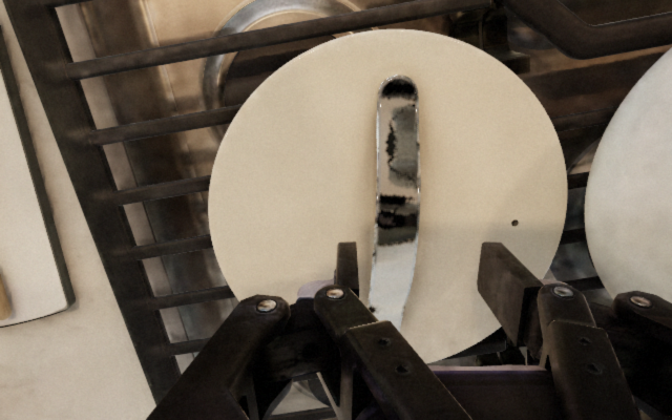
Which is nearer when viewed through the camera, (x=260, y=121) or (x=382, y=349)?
(x=382, y=349)

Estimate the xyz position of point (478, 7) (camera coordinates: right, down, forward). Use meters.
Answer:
(0.072, -0.102, 0.216)

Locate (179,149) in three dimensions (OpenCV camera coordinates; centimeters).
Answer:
(-10.9, -4.2, 29.7)

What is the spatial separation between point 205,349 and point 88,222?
19.0 cm

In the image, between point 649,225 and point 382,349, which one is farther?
point 649,225

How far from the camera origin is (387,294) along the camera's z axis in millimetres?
229

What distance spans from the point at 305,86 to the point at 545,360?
0.536 ft

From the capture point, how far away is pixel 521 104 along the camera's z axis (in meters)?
0.22

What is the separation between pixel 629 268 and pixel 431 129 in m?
0.11

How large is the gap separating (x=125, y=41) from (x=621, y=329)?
0.29m

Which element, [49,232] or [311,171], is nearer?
[311,171]

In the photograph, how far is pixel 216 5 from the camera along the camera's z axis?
271mm

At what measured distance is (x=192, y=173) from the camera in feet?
1.00

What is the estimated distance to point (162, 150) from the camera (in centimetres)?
28.9

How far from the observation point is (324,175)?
9.01 inches

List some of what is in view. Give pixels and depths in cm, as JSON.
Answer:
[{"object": "hob grate", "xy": [82, 133], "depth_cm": 23.1}]

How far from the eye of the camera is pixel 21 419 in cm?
35.1

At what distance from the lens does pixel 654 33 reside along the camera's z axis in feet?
0.72
